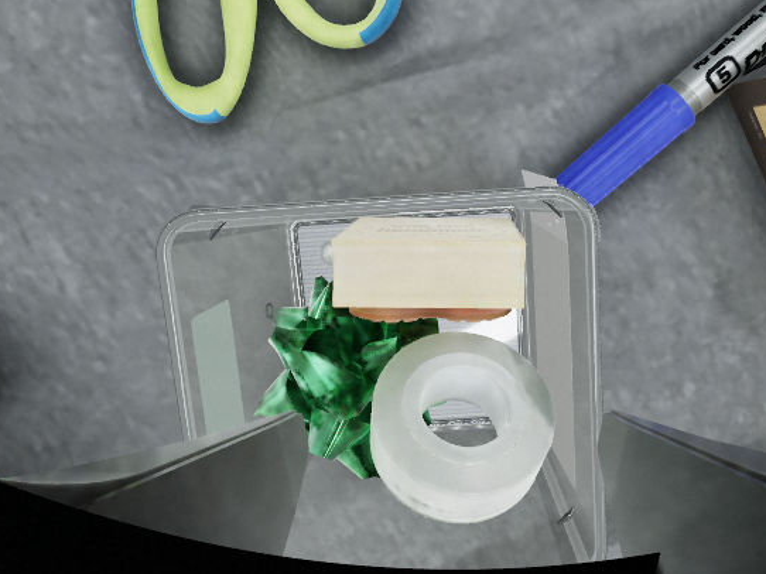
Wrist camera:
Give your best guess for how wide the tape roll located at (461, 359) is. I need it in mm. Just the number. 52
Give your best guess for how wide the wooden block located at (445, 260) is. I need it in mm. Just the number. 51
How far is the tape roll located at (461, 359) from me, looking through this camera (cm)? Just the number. 20.0
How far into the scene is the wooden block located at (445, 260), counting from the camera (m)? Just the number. 0.175
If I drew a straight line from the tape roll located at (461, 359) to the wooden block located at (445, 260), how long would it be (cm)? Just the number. 4.0
